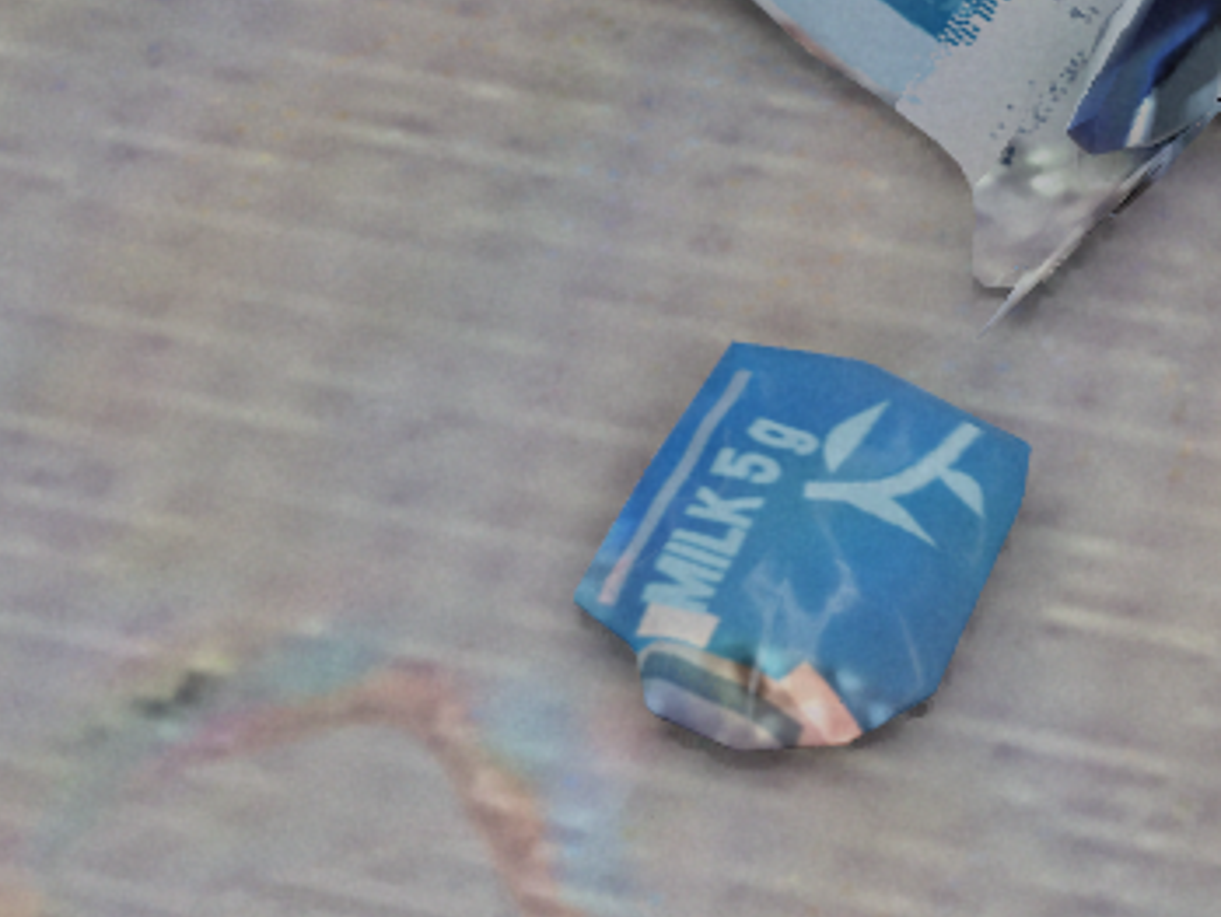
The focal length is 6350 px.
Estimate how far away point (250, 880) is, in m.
0.688
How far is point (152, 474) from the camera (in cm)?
71.7
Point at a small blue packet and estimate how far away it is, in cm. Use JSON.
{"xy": [865, 523], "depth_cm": 69.2}
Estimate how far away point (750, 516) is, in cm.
69.3
